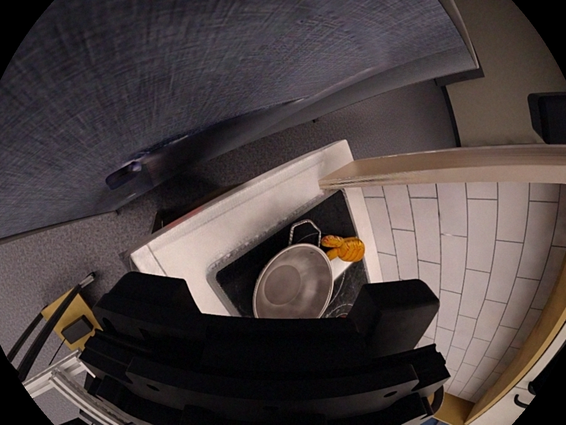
[request] to point at pixel (503, 258) how must the gripper move in left right and up down
Report lengths in m. A rough figure will do. Number only. Use signs: + is right and down.
[reply] [0.26, -0.03]
[request] In the robot's wrist image, does the tool tip move up or down to aim at pixel (316, 175)?
[reply] up
[request] Robot, how far are your fingertips from pixel (247, 287)? Report lengths in m. A rough figure will do. Number only.
[reply] 0.06
